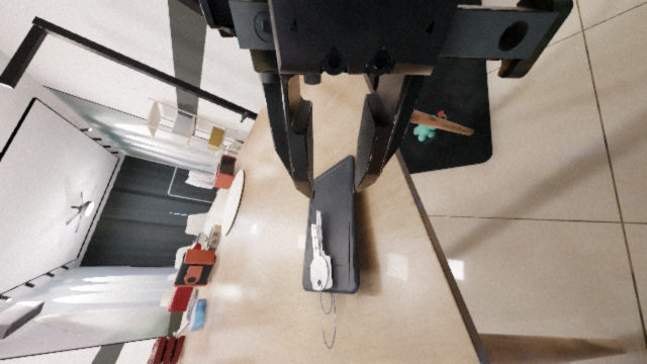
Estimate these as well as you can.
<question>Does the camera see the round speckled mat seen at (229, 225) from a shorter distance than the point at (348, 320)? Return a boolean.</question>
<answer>False</answer>
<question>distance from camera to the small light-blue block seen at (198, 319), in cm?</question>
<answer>49.4cm</answer>
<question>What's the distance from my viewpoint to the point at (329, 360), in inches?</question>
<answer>5.6in</answer>
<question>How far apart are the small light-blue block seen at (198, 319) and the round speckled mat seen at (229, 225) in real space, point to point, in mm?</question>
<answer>242mm</answer>
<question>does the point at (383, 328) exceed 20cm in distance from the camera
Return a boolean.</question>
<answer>False</answer>
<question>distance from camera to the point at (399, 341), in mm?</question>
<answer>105mm</answer>
